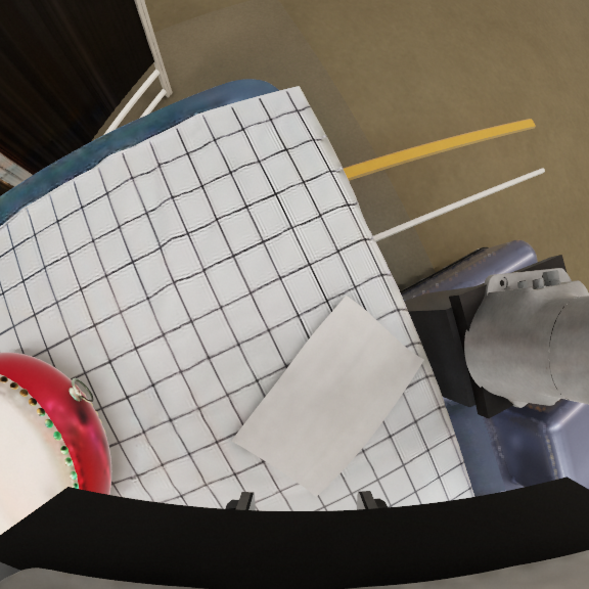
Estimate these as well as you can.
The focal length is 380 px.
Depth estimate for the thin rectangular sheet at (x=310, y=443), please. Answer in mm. 440
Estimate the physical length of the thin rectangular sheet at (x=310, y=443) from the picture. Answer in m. 0.216
